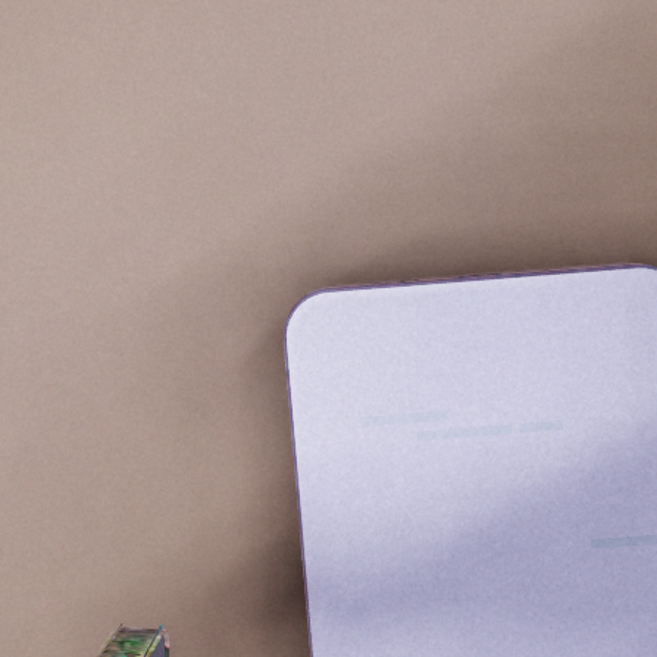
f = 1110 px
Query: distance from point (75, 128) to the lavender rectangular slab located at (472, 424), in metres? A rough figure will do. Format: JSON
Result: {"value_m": 0.10}
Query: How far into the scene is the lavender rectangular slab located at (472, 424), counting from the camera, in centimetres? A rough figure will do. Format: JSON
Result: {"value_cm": 21}
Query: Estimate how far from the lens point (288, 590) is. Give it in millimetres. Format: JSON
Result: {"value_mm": 225}
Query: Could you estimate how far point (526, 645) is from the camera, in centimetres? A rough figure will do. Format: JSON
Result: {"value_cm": 21}
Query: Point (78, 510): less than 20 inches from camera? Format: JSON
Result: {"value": true}
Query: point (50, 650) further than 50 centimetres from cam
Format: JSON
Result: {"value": false}
